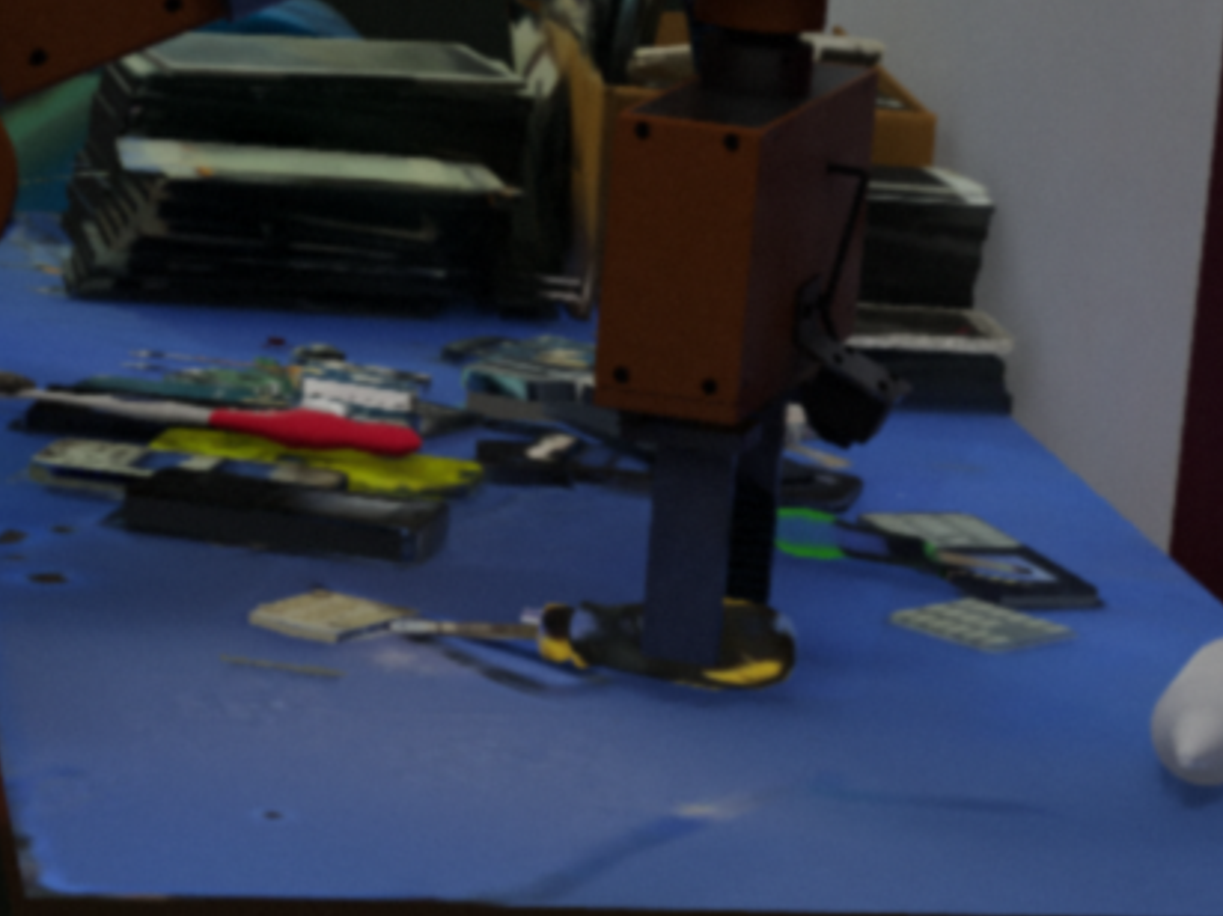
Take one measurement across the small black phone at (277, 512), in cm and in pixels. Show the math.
Physical size ≈ 10.9 cm
Edges: (125, 492), (448, 536)
Apparent size = √((448 − 125)² + (536 − 492)²) = 326 px
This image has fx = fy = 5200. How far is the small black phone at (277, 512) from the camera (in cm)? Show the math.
Depth = focal length × physical size ÷ apparent size = 5200 × 10.9 ÷ 326 = 173.9 cm
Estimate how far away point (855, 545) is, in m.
1.790
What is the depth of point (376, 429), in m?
1.848
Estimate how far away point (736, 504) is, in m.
1.633
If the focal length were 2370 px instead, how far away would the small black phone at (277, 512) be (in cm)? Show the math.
Depth = focal length × physical size ÷ apparent size = 2370 × 10.9 ÷ 326 = 79.2 cm
